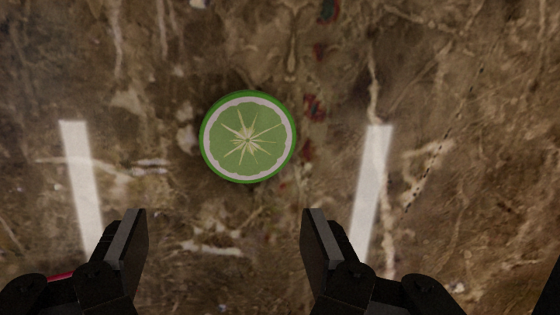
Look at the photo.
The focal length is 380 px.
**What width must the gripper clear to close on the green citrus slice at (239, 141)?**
about 5.0 centimetres

